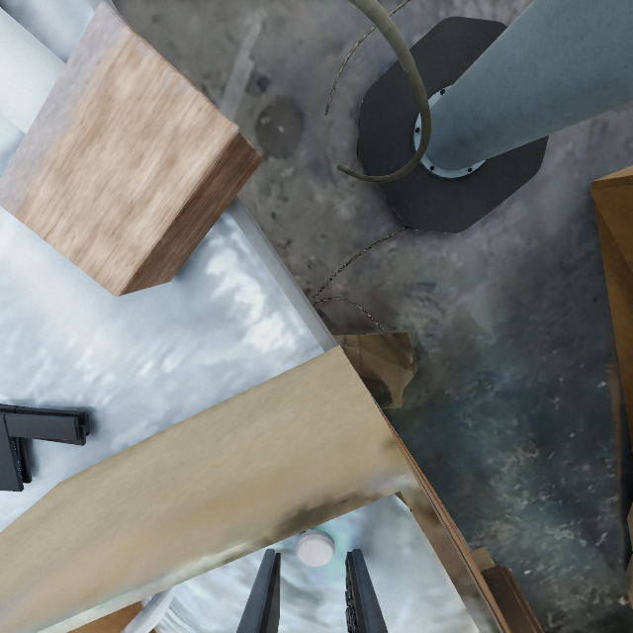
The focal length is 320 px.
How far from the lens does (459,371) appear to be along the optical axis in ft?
3.399

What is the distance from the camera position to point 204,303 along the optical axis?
0.193 m

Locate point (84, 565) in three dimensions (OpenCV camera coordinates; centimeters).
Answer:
(-7.6, 8.1, 10.3)

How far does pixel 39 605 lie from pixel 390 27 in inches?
16.25

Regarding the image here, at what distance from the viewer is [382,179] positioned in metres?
0.592

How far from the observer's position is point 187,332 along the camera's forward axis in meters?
0.198

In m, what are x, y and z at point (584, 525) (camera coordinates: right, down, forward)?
(1.026, 0.802, 1.213)

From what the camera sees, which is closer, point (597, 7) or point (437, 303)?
point (597, 7)

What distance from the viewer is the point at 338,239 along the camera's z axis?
92.2cm

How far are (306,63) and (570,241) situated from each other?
884mm

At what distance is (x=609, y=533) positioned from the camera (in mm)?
1223

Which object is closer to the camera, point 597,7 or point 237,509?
point 237,509

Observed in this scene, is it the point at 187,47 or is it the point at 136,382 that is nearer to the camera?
the point at 136,382

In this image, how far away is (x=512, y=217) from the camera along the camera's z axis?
0.904m

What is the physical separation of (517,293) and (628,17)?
78.5 centimetres

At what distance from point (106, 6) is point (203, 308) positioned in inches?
5.23

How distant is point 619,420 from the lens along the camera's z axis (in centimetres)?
108.7
